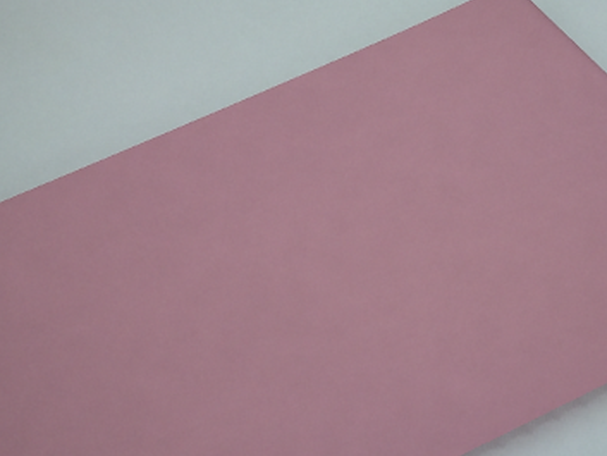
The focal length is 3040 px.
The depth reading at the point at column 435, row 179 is 42.9 centimetres.
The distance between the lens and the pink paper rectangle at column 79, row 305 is 41.4 centimetres.
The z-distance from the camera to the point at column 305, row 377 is 40.3 centimetres.
